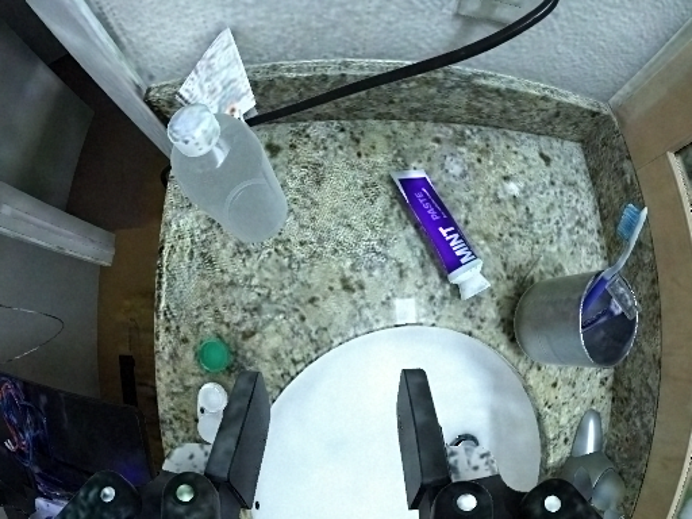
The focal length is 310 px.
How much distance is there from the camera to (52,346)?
32.49 inches

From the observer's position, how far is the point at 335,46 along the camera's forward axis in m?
0.237

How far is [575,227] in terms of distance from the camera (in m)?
0.305

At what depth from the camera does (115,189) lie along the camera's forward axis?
127.5 centimetres

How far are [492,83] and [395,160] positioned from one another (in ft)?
0.445

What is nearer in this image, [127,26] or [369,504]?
[127,26]

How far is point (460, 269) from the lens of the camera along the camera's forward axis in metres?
0.260

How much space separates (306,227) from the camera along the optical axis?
0.302 meters

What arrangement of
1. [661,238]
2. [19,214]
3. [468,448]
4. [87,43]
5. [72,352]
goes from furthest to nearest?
[72,352] → [19,214] → [661,238] → [87,43] → [468,448]

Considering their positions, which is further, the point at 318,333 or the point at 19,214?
the point at 19,214

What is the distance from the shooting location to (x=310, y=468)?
0.356 m

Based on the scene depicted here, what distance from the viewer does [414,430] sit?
64 mm

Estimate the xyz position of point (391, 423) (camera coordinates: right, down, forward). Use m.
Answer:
(0.066, 0.238, 0.401)

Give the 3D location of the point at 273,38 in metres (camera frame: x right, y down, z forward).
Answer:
(-0.065, -0.197, 0.221)

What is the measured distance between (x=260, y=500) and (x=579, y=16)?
613 millimetres

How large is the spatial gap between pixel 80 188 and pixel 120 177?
0.344 m

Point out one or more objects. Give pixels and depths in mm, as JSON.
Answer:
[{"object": "razor", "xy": [618, 295], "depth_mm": 178}, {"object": "small green cap", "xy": [214, 360], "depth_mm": 274}, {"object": "white paper label", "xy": [223, 88], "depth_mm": 215}, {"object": "black power cord", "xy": [376, 81], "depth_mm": 169}, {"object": "tap", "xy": [584, 472], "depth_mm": 213}, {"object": "translucent bottle", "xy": [226, 196], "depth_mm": 187}]

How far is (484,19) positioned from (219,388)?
0.416m
